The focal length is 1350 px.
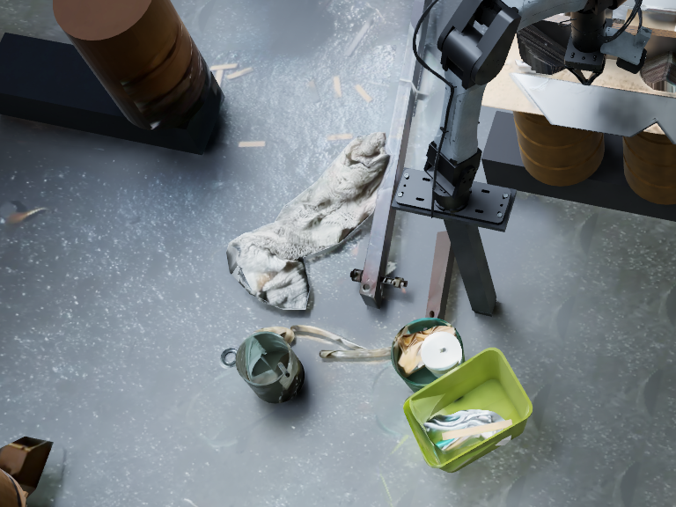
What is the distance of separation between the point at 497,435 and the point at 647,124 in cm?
66.7

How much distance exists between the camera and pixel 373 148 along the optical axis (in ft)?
9.765

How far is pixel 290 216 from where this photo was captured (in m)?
2.986

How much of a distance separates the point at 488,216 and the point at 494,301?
50.8 cm

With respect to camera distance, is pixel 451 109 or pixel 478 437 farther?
pixel 478 437

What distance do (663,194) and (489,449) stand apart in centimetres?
61.7

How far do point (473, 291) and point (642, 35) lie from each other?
2.267 feet

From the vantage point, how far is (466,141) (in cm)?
221.5

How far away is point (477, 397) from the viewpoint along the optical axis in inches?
108.57

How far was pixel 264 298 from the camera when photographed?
2.936m

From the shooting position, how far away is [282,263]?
293.5cm

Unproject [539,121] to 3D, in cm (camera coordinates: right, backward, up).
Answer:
(38.5, -256.8, 25.2)

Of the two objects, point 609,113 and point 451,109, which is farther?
point 609,113

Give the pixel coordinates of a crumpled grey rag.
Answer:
[331,205]

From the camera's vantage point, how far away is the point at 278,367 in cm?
286.8

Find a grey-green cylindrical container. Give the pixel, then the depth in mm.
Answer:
[260, 352], 2871 mm

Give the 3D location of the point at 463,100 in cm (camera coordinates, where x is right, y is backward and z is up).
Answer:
(19.8, -212.2, 24.1)

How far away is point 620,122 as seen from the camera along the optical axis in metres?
2.383

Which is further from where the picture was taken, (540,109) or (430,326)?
(430,326)
